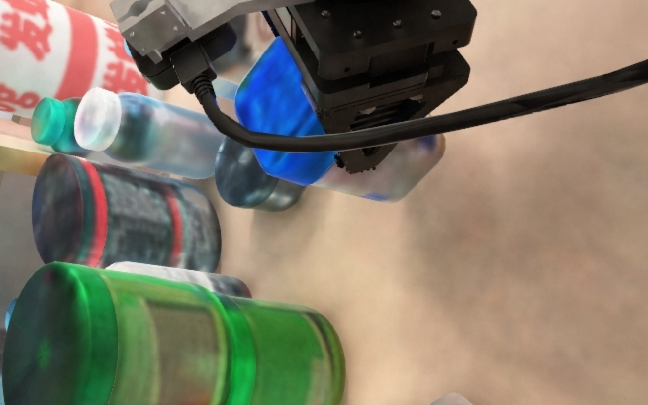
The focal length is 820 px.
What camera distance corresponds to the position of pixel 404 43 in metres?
0.31

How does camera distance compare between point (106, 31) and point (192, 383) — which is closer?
point (192, 383)

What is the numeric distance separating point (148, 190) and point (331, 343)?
0.573 feet

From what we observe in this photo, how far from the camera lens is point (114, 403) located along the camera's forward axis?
1.251 feet

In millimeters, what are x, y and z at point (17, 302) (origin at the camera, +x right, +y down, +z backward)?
(-164, 54, -429)

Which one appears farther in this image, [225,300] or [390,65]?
[225,300]

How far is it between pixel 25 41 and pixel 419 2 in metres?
0.38

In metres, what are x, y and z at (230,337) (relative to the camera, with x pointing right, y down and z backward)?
(-0.050, 0.072, -0.434)

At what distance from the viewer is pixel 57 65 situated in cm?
61.1

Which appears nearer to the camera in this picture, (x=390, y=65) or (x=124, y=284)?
(x=390, y=65)

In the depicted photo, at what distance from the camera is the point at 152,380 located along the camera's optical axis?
0.39m

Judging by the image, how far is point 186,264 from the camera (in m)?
0.57

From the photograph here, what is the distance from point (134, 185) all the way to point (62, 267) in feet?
0.54

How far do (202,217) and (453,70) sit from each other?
29.4 cm

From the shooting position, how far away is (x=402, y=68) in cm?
32.4

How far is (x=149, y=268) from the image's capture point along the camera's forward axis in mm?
514

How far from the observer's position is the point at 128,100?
0.56 metres
